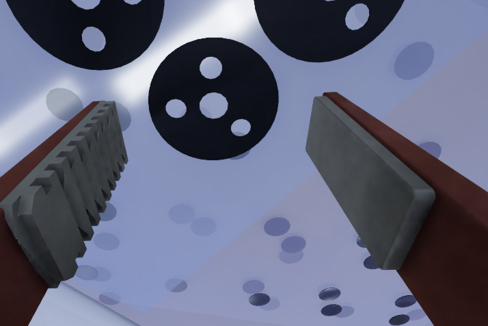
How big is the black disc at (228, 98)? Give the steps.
True size ≈ 4.6 cm
Edge pixels: (148, 98), (278, 98)
Size in pixels = 278 - 148 = 130 px
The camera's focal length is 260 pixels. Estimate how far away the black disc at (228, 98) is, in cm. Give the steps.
Distance = focal length · true size / size in pixels = 260 · 4.6 / 130 = 9.2 cm
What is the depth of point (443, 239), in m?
0.036
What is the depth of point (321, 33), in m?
0.082
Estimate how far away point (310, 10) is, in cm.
7.8
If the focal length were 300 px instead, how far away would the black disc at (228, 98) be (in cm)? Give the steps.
Distance = focal length · true size / size in pixels = 300 · 4.6 / 130 = 10.6 cm
